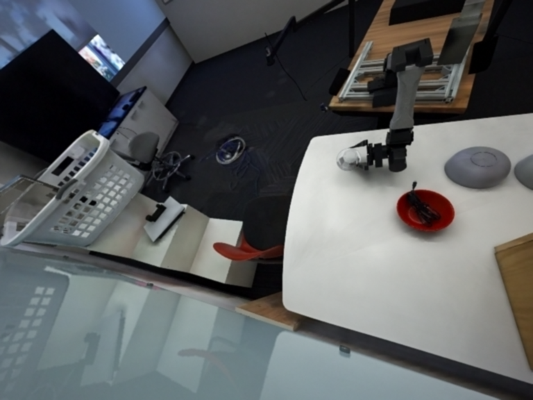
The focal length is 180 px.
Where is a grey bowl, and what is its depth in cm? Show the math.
Location: (484, 169)
Edges: (477, 146), (477, 188)
Span in pixels = 188 - 146 = 42 px
Real span ≈ 15.6 cm
Depth = focal length · real span / span in pixels = 180 · 15.6 / 42 = 66.9 cm
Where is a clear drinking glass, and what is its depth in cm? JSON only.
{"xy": [348, 160], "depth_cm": 89.1}
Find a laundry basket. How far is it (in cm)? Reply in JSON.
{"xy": [39, 226], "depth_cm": 87.3}
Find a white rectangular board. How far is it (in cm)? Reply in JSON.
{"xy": [152, 228], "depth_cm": 128.6}
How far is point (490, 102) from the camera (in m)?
1.50
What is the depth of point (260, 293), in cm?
148.0
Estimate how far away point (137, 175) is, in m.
1.15
